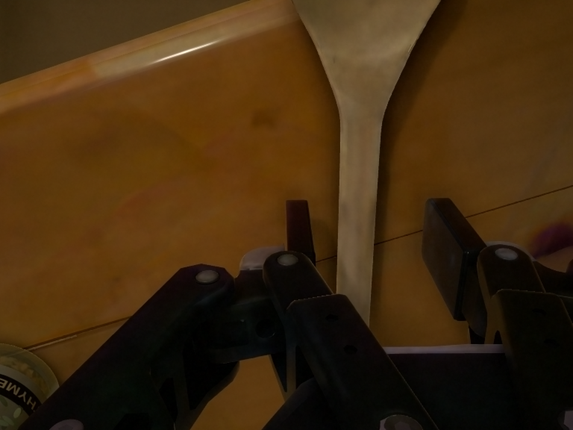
If I'm looking through this camera, how far away is pixel column 177, row 29? I need it in cm. Return JSON.
Answer:
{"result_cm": 17}
I want to know how far pixel column 442, row 351 is from the camera. I need it in cm. Return JSON.
Answer:
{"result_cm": 10}
Is distance camera to pixel column 389, row 352 smaller than 20 centimetres? Return JSON.
Answer:
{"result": true}
Next: pixel column 188, row 419 or pixel column 135, row 62, which is closer to the camera? Return JSON.
Answer:
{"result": "pixel column 188, row 419"}
Of the two, pixel column 54, row 56 and pixel column 196, row 51, which is closest to the camera? Return JSON.
Answer:
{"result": "pixel column 196, row 51"}
How far do you reckon pixel column 196, row 51 is from pixel column 177, row 29? I need it in cm. Return JSON.
Answer:
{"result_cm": 1}
Any idea how far pixel column 442, row 351 is from pixel column 389, row 352? I need it in cm. Return JSON.
Answer:
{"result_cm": 1}
